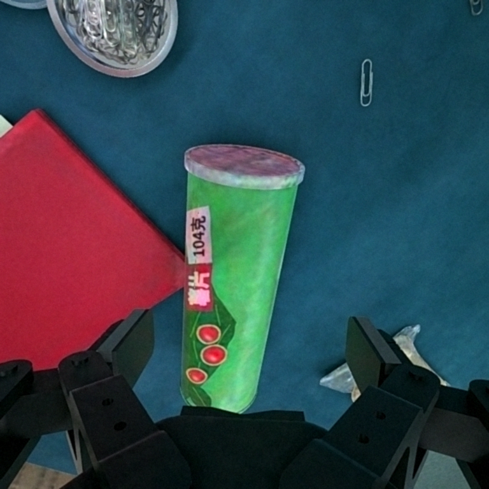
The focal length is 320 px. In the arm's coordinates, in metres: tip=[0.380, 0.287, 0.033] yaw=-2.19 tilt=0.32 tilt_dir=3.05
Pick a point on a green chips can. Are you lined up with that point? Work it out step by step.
Green chips can: pixel (230, 277)
Going straight down, the gripper lands at: (238, 268)
Error right in the image ≈ -0.005 m
Error up in the image ≈ -0.006 m
Image right, in the arm's axes = (cos(yaw), sin(yaw)) = (cos(-2.19), sin(-2.19)) = (-0.580, -0.814)
Image up, in the arm's axes = (-sin(yaw), cos(yaw)) = (0.814, -0.580)
Move = error right × image right + error up × image up = -0.005 × (-0.580, -0.814) + (-0.006) × (0.814, -0.580) = (-0.002, 0.008) m
Target = tip + move = (0.380, 0.287) + (-0.002, 0.008) = (0.378, 0.295) m
Length of the move = √((-0.002)² + 0.008²) = 0.008 m
Lined up (within 0.02 m)? 0.008 < 0.02, so yes
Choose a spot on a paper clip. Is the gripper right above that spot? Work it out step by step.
Paper clip: pixel (85, 9)
Going straight down, the gripper lands at: (238, 268)
Error right in the image ≈ -0.069 m
Error up in the image ≈ 0.129 m
Image right, in the arm's axes = (cos(yaw), sin(yaw)) = (cos(-2.19), sin(-2.19)) = (-0.580, -0.814)
Image up, in the arm's axes = (-sin(yaw), cos(yaw)) = (0.814, -0.580)
Move = error right × image right + error up × image up = -0.069 × (-0.580, -0.814) + 0.129 × (0.814, -0.580) = (0.145, -0.019) m
Target = tip + move = (0.380, 0.287) + (0.145, -0.019) = (0.525, 0.268) m
Length of the move = √(0.145² + (-0.019)²) = 0.146 m
Lined up (within 0.02 m)? 0.146 ≥ 0.02, so no
